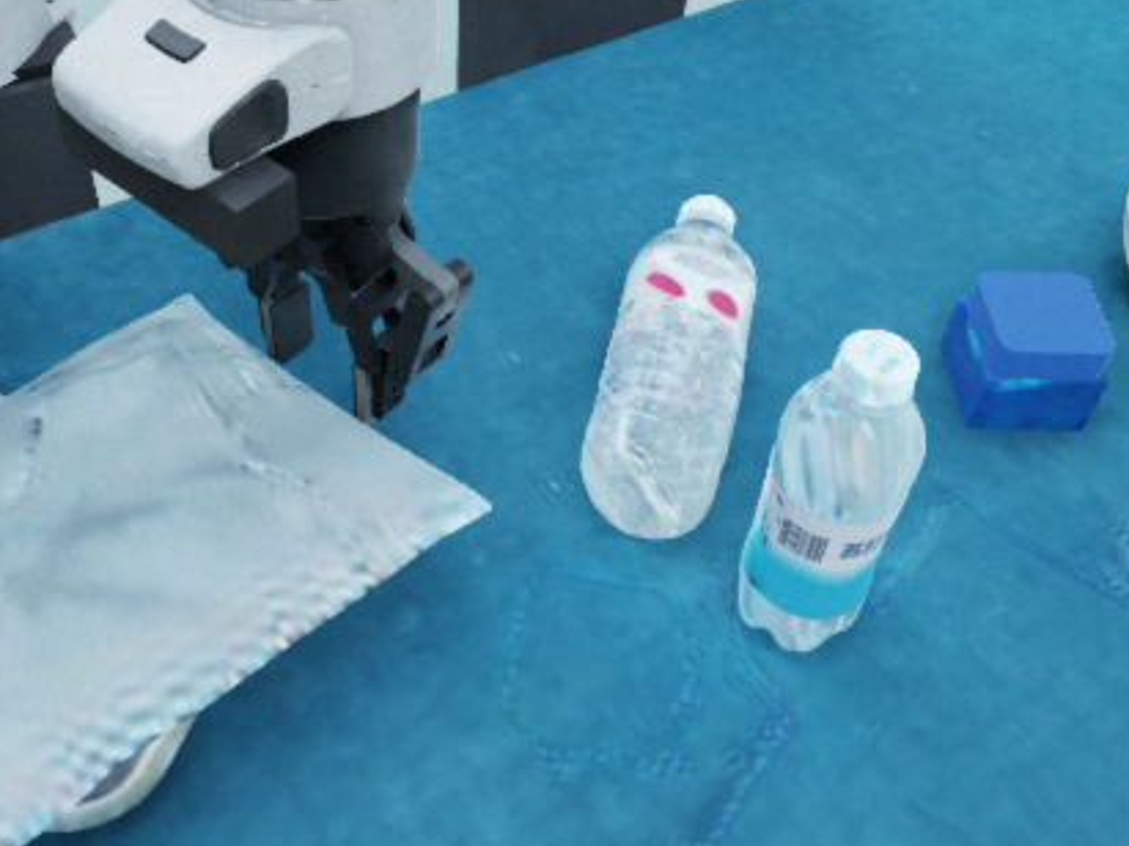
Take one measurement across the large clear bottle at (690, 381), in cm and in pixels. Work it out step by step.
Actual size ≈ 6.9 cm
Opposite edges: (605, 359), (741, 395)
Size in pixels = √((741 − 605)² + (395 − 359)²) = 141 px
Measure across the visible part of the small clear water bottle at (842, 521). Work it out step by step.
Actual size ≈ 5.3 cm
Opposite edges: (761, 496), (887, 535)
Size in pixels = √((887 − 761)² + (535 − 496)²) = 132 px
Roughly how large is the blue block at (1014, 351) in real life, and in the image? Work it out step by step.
Actual size ≈ 9.1 cm
Opposite edges: (942, 351), (1111, 351)
Size in pixels = 1111 − 942 = 169 px
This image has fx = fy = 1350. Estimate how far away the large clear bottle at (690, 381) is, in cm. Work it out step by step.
Distance from the camera = focal length × actual size / size in pixels = 1350 × 6.9 / 141 = 66.1 cm
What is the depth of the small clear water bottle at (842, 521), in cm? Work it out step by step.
Distance from the camera = focal length × actual size / size in pixels = 1350 × 5.3 / 132 = 54.2 cm
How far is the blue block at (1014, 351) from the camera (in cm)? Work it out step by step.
Distance from the camera = focal length × actual size / size in pixels = 1350 × 9.1 / 169 = 72.7 cm
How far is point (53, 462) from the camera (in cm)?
53.2
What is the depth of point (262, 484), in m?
0.529
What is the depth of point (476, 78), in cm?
119.9
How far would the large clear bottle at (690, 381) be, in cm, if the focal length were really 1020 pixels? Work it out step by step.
Distance from the camera = focal length × actual size / size in pixels = 1020 × 6.9 / 141 = 49.9 cm
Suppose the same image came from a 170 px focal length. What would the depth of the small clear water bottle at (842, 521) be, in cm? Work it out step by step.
Distance from the camera = focal length × actual size / size in pixels = 170 × 5.3 / 132 = 6.8 cm
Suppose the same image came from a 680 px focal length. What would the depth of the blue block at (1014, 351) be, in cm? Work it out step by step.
Distance from the camera = focal length × actual size / size in pixels = 680 × 9.1 / 169 = 36.6 cm
